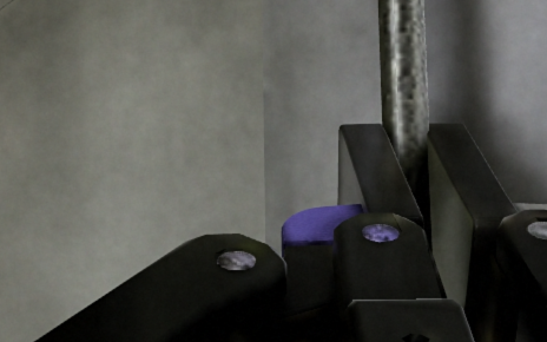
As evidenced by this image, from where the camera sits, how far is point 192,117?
20.42 inches

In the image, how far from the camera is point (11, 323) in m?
0.707

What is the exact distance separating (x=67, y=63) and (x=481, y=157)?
0.540 m

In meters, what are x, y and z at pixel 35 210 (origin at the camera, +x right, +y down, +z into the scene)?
(-0.165, 0.027, 0.686)

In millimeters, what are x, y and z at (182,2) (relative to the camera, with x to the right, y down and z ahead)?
(-50, -91, 537)

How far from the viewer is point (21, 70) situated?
2.399 feet

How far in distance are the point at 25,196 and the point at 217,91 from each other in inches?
10.21

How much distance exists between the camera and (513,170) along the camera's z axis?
0.589 feet

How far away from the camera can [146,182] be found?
55.5 centimetres

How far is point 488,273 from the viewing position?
133 mm

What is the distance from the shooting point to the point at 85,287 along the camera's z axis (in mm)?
610

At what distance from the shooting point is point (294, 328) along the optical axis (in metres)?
0.119

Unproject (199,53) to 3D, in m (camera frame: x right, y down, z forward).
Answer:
(-0.039, -0.061, 0.518)

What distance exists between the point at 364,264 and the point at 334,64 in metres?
0.113

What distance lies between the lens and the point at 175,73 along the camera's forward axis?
53.8 cm

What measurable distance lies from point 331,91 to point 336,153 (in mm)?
14

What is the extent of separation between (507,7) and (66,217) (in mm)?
496
